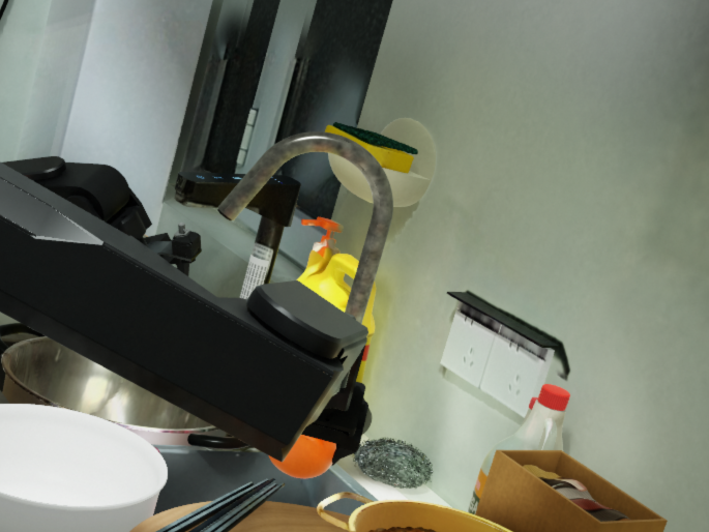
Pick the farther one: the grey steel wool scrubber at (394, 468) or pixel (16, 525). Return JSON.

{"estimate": "grey steel wool scrubber at (394, 468)"}

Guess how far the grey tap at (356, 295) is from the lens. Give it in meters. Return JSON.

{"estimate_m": 1.59}

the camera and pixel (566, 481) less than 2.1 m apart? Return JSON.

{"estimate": true}

